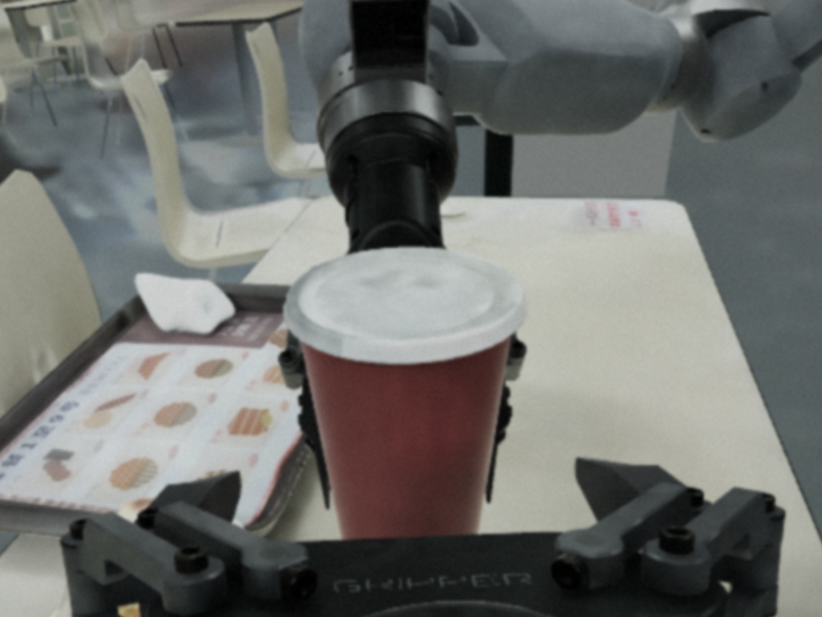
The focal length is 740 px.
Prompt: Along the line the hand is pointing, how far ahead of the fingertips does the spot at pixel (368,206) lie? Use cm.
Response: 16.1

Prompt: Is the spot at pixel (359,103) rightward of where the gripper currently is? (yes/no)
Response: no

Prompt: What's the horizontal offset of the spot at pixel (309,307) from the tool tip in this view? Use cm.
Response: left by 3.3

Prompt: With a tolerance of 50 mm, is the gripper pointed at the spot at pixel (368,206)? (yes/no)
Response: no

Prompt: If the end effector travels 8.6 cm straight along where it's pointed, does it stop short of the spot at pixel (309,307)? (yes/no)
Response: no

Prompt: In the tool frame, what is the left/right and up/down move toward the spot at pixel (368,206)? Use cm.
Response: left by 1.2; up by 8.3

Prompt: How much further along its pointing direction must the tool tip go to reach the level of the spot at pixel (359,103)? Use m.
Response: 0.189

